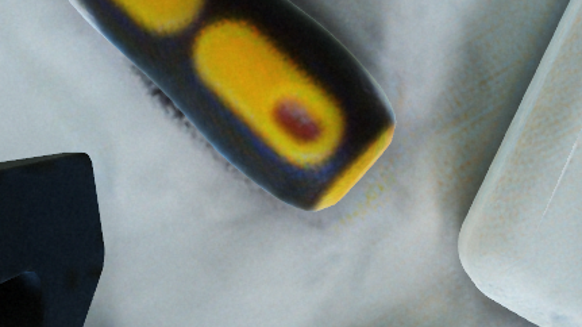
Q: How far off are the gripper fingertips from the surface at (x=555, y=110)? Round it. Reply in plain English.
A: Estimated at 5 centimeters.
